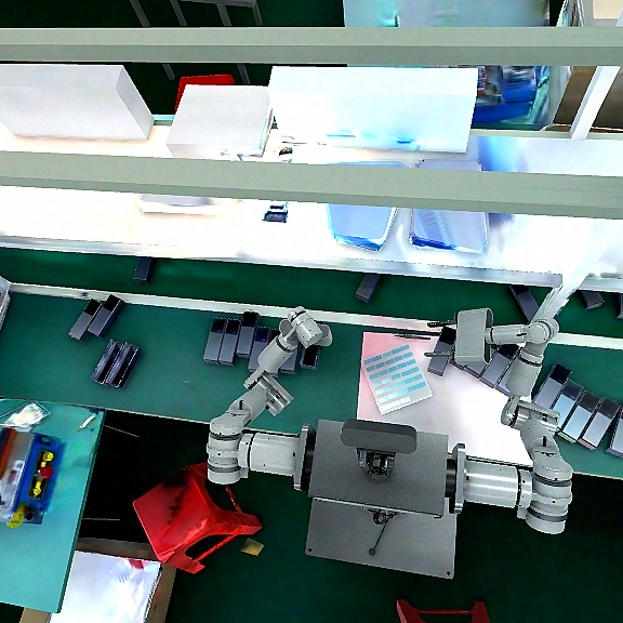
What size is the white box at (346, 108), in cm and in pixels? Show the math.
Physical span ≈ 55.8 cm
Endpoints: (272, 108), (473, 110)
Apparent span = √((473 - 272)² + (110 - 108)²) = 201 px
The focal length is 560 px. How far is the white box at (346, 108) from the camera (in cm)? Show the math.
Depth = focal length × physical span / apparent span = 560 × 55.8 / 201 = 155.5 cm
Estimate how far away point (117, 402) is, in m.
2.037
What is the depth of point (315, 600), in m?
2.397
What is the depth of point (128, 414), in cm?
281.0
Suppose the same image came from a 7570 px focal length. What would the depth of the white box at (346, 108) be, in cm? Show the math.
Depth = focal length × physical span / apparent span = 7570 × 55.8 / 201 = 2101.5 cm
